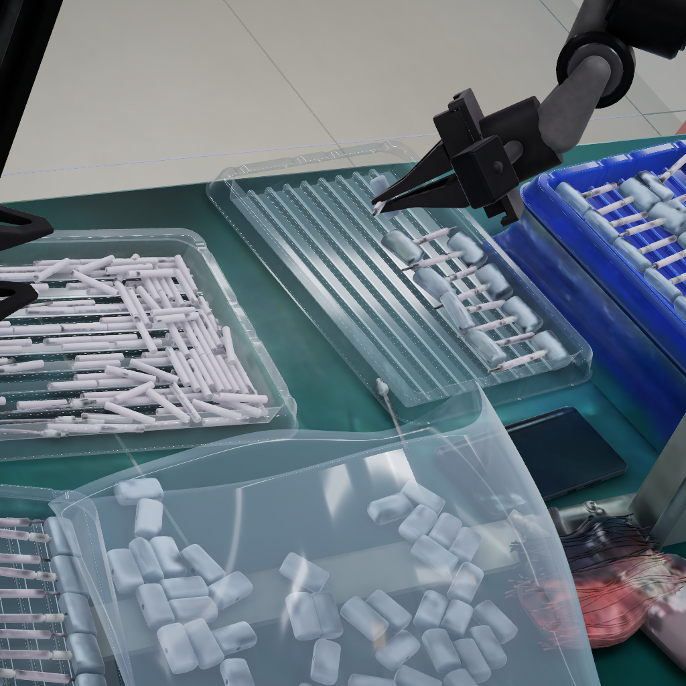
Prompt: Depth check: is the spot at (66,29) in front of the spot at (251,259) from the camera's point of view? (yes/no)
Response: No

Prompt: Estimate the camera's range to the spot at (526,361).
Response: 2.09 m or so.

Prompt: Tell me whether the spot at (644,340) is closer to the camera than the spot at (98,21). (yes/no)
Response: Yes

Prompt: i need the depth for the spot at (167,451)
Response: The camera is 1.87 m from the spot at (167,451).

